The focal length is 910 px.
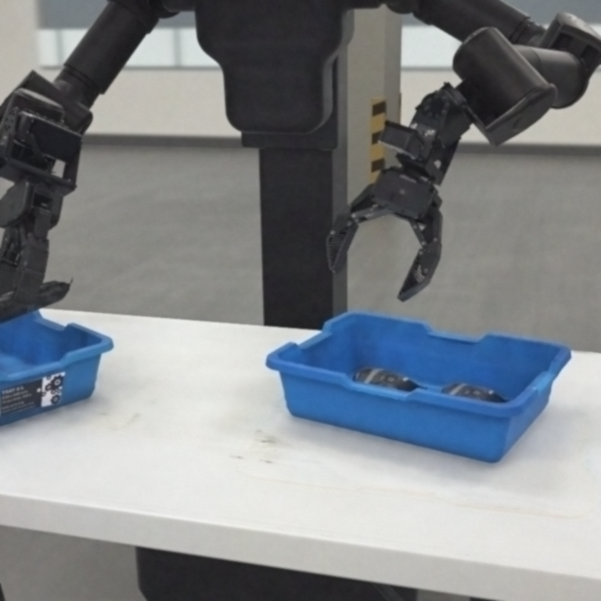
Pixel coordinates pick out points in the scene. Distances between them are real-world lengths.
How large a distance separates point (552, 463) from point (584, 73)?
0.585 metres

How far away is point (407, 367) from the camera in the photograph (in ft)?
4.048

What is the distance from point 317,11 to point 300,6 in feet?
0.092

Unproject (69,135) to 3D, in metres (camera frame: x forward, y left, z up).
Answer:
(1.210, 0.308, 0.220)

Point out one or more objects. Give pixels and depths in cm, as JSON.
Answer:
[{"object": "blue bin", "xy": [314, 374], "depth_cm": 104.9}]

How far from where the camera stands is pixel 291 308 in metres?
1.849

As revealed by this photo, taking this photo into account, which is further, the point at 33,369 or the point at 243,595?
the point at 243,595

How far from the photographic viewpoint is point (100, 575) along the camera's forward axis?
6.956ft

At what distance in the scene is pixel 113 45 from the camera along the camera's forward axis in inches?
60.99

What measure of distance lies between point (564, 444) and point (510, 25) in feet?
2.241

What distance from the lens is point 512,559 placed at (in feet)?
2.662

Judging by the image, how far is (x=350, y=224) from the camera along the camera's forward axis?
117.7 centimetres

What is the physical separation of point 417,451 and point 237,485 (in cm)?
21.4

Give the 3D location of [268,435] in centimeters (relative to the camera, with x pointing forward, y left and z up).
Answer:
(106.7, 3.8, -15.9)

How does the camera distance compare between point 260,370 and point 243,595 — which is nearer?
point 260,370

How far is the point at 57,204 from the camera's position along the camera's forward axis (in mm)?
1158

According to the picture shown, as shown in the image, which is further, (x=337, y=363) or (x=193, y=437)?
(x=337, y=363)

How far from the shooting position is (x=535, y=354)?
114.1cm
